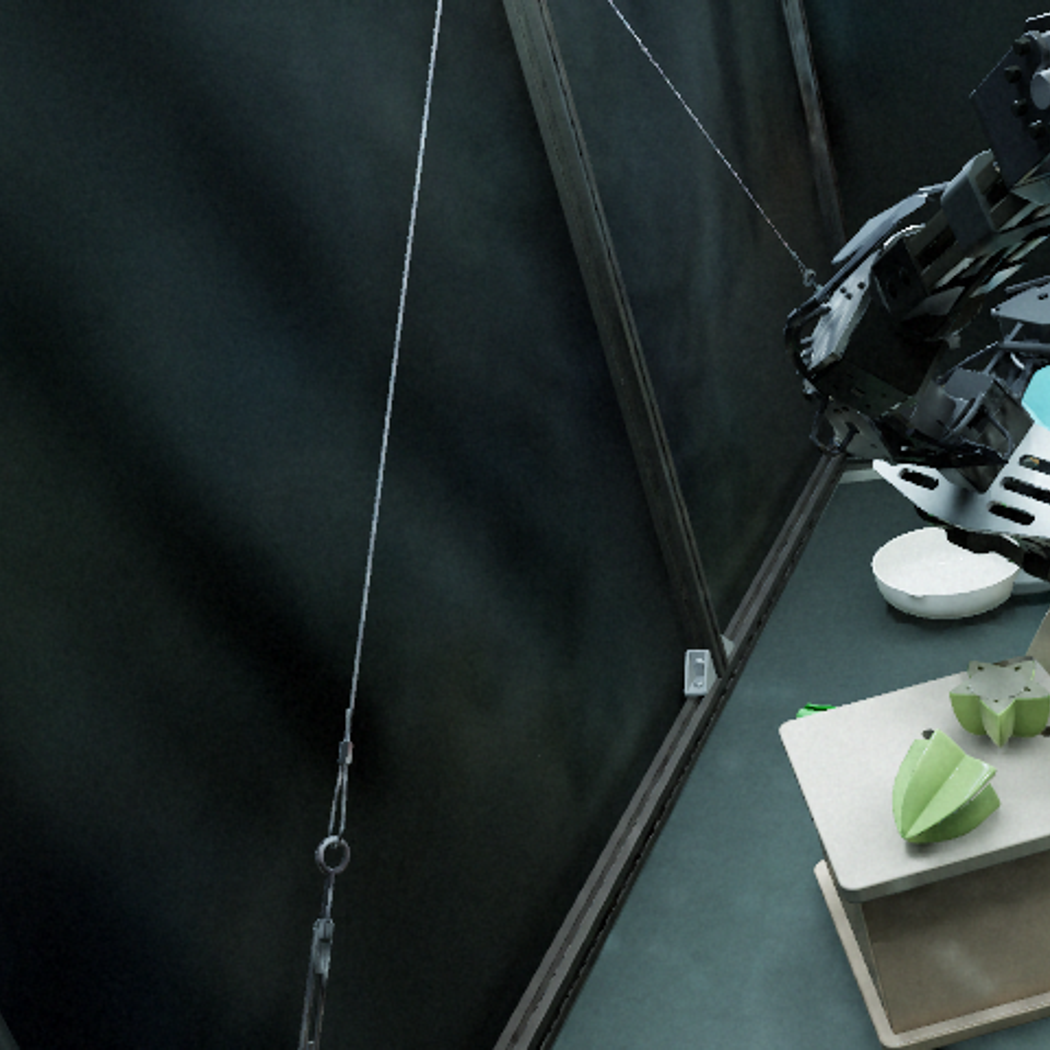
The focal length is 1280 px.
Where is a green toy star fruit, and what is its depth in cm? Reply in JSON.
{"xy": [983, 707], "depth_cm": 63.5}
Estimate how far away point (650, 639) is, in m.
0.913
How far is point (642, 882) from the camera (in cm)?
80.2
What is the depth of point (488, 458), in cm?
73.6
